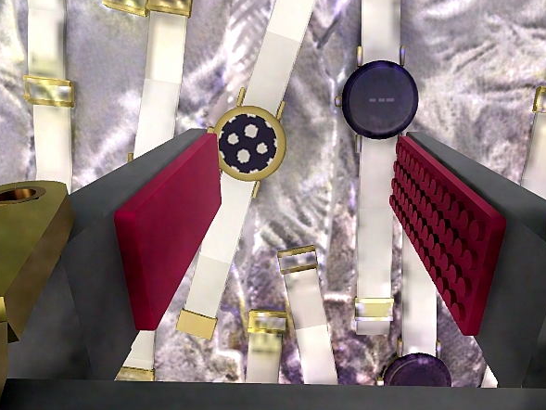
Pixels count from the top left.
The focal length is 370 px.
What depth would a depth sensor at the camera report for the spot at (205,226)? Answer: 9.4 cm
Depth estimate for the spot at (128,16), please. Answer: 18.3 cm
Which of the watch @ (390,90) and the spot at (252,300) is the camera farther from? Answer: the spot at (252,300)
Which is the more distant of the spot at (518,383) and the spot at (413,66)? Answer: the spot at (413,66)
